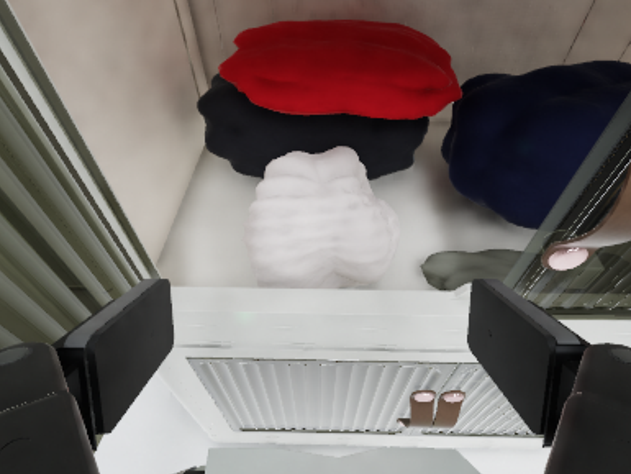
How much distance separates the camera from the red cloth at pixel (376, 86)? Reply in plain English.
Looks like 0.239 m.
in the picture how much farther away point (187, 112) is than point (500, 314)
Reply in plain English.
0.249 m.
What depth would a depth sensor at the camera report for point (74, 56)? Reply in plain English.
Depth: 0.182 m.
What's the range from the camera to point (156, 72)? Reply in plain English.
Approximately 0.272 m.
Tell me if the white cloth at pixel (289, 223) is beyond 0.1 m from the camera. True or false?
True.
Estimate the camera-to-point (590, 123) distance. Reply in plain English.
Around 0.225 m.
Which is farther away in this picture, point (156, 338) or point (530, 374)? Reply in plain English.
Point (156, 338) sits farther back.
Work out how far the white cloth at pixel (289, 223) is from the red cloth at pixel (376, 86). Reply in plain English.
I'd say 0.114 m.
